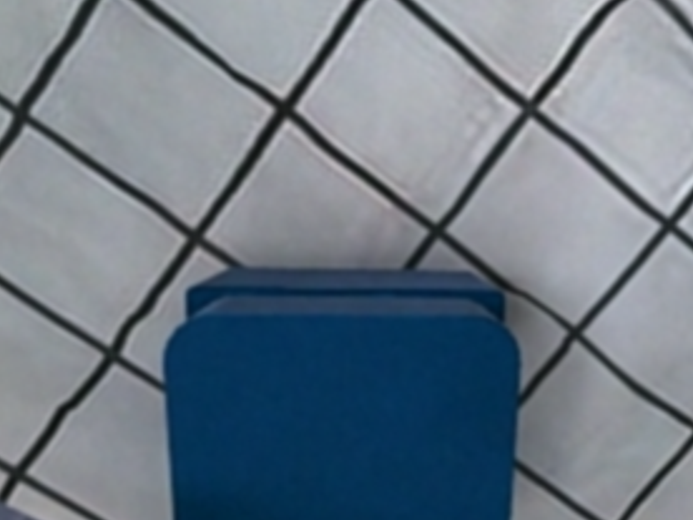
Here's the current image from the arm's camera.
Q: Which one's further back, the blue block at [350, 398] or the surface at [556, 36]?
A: surface at [556, 36]
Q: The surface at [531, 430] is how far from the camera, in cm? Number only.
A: 15.4
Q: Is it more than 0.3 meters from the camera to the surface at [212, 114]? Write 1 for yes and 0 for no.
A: 0
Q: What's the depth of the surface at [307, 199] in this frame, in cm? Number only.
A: 15.1
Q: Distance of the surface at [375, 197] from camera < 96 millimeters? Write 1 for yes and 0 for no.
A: 0
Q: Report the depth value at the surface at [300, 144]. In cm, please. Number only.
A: 15.1
